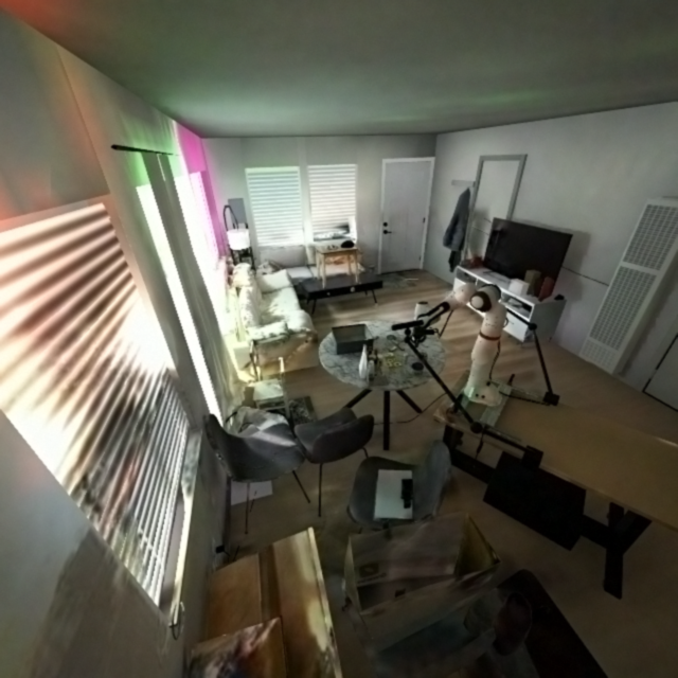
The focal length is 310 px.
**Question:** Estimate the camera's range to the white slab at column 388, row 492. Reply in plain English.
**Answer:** Somewhere near 1.75 m.

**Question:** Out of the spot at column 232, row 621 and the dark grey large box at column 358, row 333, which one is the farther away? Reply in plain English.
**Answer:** The dark grey large box at column 358, row 333.

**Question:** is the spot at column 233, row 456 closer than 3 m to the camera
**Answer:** Yes

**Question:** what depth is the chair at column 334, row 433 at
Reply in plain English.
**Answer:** The camera is 1.75 m from the chair at column 334, row 433.

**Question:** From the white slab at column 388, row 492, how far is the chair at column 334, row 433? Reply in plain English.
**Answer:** ~0.45 m

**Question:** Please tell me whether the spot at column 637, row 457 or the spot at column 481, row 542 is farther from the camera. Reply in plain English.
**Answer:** The spot at column 637, row 457 is further.

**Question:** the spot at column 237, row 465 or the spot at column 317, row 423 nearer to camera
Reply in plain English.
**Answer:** I'd say the spot at column 237, row 465.

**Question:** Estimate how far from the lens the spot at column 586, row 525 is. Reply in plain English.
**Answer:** The camera is 1.91 m from the spot at column 586, row 525.

